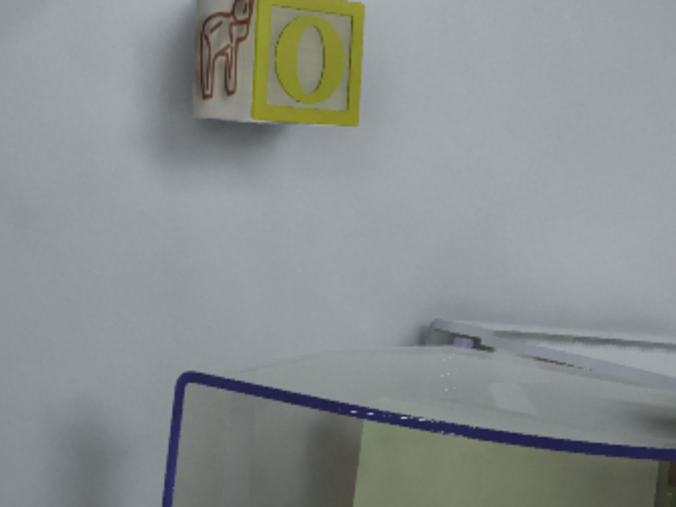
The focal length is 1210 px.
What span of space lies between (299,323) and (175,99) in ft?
0.224

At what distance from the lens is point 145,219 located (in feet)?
0.951

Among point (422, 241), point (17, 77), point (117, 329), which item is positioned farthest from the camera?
point (422, 241)

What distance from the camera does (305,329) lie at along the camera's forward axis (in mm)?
319

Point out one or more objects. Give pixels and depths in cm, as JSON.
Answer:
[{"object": "small yellow-framed cube", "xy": [271, 47], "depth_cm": 27.1}]

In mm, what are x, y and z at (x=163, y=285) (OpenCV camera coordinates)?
(-42, 8, 294)

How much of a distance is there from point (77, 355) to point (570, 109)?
0.171 m

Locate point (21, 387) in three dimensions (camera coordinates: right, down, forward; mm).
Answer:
(-71, 30, 277)

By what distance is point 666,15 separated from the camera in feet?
1.276

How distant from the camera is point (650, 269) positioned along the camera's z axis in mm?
396

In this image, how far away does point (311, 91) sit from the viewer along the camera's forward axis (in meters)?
0.278

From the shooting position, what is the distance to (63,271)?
0.916 feet

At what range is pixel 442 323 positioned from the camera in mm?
337

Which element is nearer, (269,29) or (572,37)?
(269,29)

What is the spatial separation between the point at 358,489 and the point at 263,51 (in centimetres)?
11.6

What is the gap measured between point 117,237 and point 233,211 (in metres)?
0.032

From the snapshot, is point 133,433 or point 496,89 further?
point 496,89

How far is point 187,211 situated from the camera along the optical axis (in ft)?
0.971
